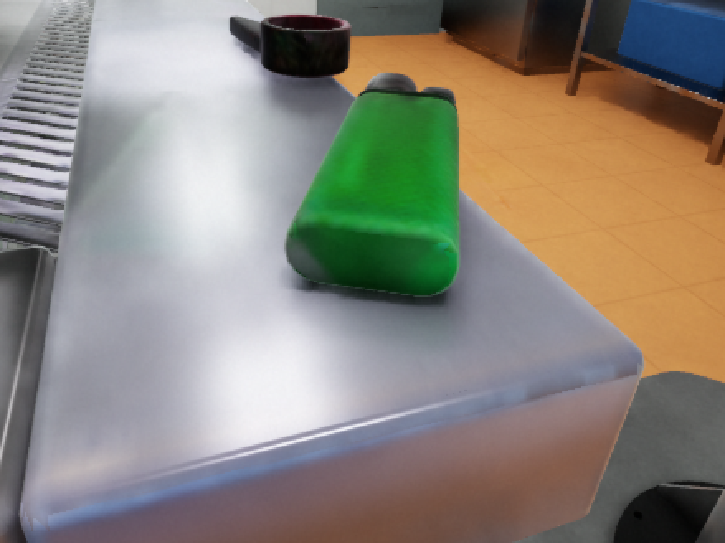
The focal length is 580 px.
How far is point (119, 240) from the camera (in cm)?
9.4
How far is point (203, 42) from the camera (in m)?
0.215
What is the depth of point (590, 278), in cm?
148.0
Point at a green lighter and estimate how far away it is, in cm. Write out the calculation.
Pixel: (365, 187)
Opposite edges: (317, 172), (458, 192)
Size in pixels = √((458 - 317)² + (192 - 172)²) = 142 px
Real size ≈ 2.3 cm
Depth = focal length × real size / size in pixels = 580 × 2.3 / 142 = 9.4 cm
